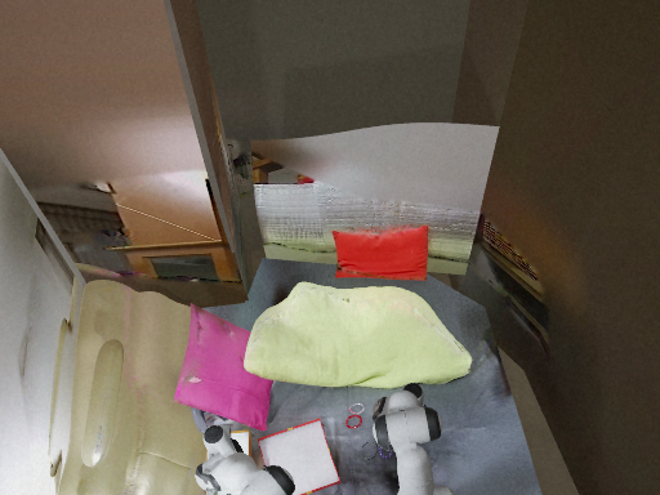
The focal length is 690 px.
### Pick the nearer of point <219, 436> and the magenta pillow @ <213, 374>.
Point <219, 436>.

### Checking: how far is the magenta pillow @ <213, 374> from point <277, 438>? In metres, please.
0.38 m.

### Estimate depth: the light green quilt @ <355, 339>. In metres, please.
2.96 m.

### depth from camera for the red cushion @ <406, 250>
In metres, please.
3.10 m.

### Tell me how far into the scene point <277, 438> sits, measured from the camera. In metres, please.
2.82 m.

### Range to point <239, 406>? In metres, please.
2.78 m.

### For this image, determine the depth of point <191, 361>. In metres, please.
2.76 m.

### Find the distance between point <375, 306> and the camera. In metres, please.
3.05 m.

